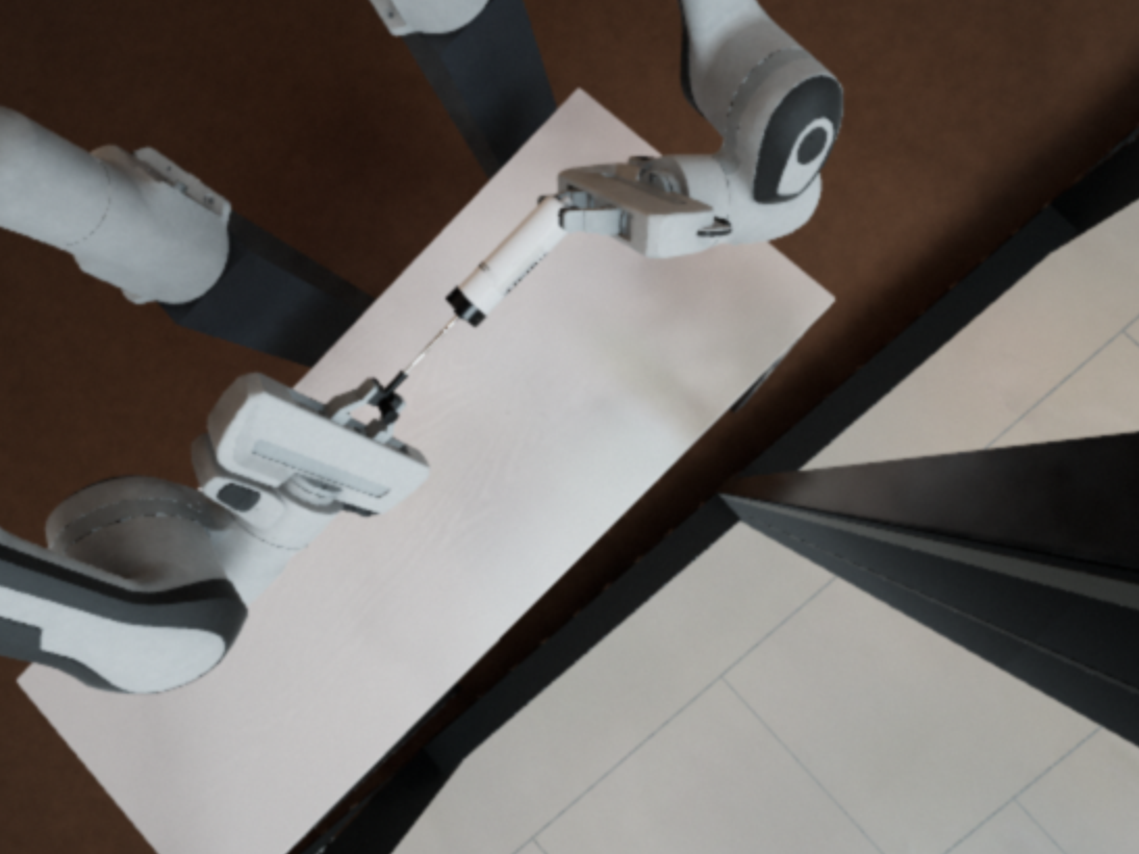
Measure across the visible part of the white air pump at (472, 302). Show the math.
Actual size ≈ 25.9 cm
Edge pixels: (377, 407), (568, 197)
Apparent size = √((568 − 377)² + (407 − 197)²) = 284 px
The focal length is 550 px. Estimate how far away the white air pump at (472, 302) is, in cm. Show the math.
Depth = focal length × actual size / apparent size = 550 × 25.9 / 284 = 50.2 cm
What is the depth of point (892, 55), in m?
1.479
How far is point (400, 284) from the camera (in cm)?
78.1
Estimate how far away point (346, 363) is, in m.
0.784
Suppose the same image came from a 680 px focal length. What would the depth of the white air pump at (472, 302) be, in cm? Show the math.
Depth = focal length × actual size / apparent size = 680 × 25.9 / 284 = 62.0 cm
